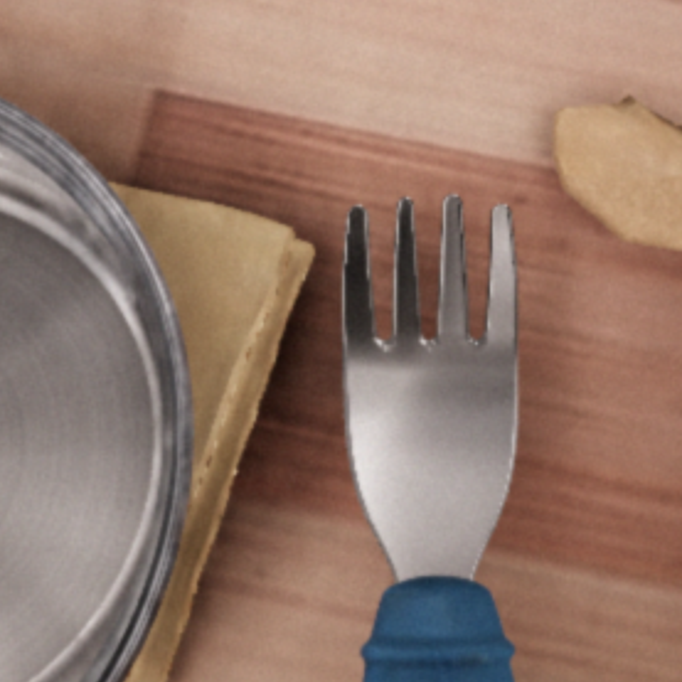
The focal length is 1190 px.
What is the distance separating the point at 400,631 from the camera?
15.2cm

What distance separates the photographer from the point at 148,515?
178mm

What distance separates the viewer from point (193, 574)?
18.1 cm

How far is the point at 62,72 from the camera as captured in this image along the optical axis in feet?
0.650

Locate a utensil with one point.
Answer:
[427,429]

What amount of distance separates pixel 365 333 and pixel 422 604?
0.121ft

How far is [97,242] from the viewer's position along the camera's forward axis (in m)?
0.182

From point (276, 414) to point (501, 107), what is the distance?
0.061 m

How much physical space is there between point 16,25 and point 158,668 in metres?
0.104

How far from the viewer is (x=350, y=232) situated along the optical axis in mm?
166

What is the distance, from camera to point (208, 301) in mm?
182

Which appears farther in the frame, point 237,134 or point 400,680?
point 237,134

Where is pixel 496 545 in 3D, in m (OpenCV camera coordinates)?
(0.023, 0.030, 0.183)

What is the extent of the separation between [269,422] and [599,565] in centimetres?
5.4

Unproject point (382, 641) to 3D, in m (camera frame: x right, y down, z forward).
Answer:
(0.005, 0.036, 0.153)

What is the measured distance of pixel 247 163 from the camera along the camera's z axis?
19.4 centimetres

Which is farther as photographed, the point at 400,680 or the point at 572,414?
the point at 572,414
